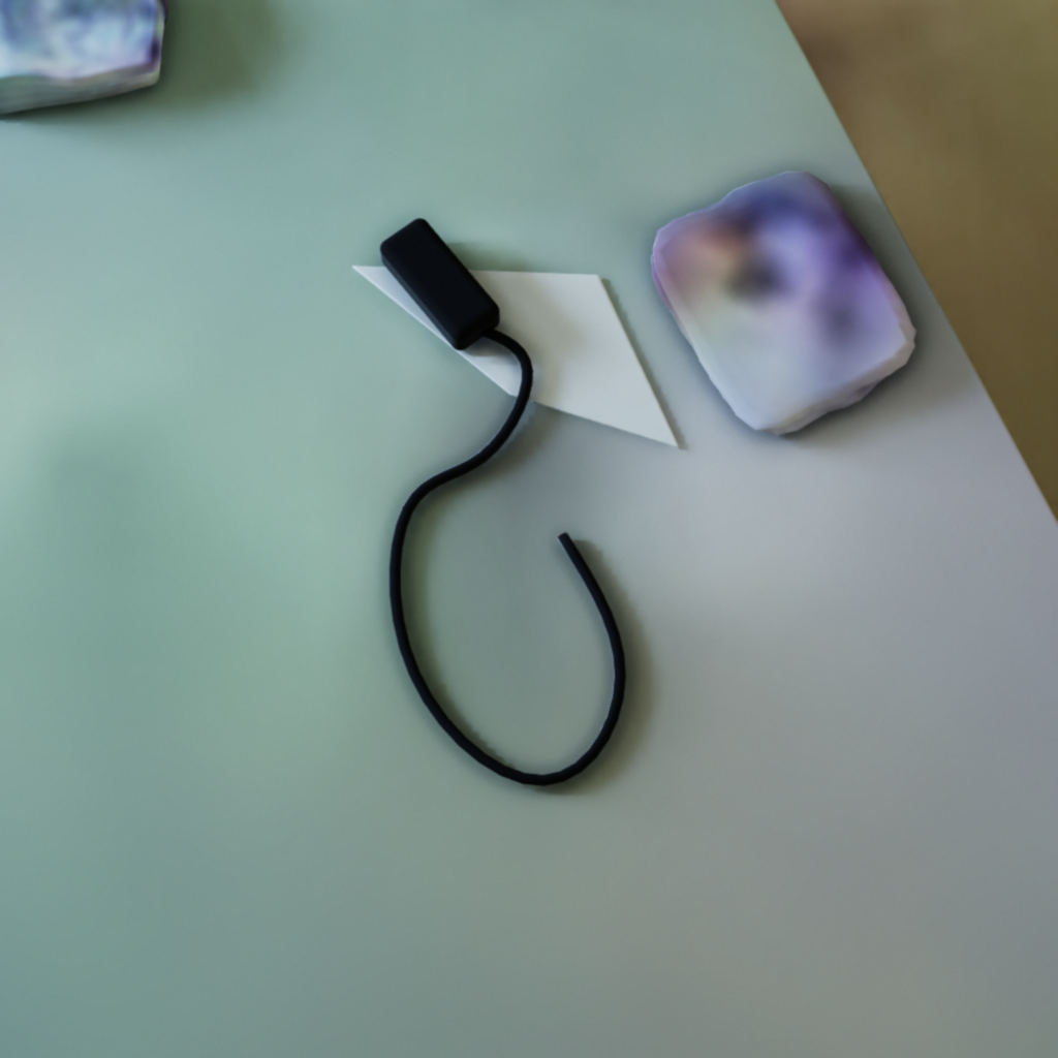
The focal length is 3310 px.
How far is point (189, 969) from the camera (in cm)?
161.3
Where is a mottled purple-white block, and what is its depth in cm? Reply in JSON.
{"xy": [748, 282], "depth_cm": 173.5}
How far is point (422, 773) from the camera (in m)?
1.652
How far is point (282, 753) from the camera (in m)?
1.653
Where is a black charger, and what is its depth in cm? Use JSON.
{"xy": [436, 294], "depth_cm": 171.7}
